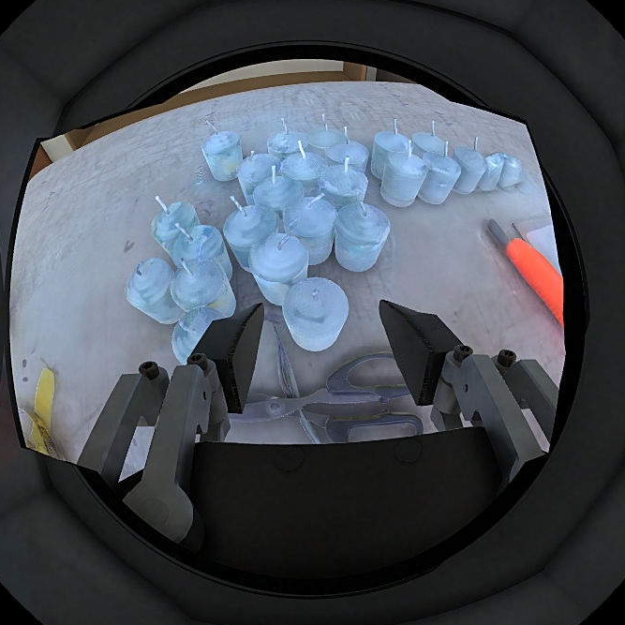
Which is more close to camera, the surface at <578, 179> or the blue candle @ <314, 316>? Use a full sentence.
The surface at <578, 179> and the blue candle @ <314, 316> differ in depth, and the closer of them is the surface at <578, 179>.

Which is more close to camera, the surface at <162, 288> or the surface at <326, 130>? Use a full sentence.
The surface at <162, 288> and the surface at <326, 130> differ in depth, and the closer of them is the surface at <162, 288>.

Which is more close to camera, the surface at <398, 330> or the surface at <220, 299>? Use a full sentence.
The surface at <398, 330> and the surface at <220, 299> differ in depth, and the closer of them is the surface at <398, 330>.

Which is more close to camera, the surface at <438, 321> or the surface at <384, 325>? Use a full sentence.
The surface at <438, 321> and the surface at <384, 325> differ in depth, and the closer of them is the surface at <438, 321>.

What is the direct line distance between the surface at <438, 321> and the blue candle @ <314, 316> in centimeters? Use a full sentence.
The vector from the surface at <438, 321> to the blue candle @ <314, 316> has a length of 7.6 centimeters.

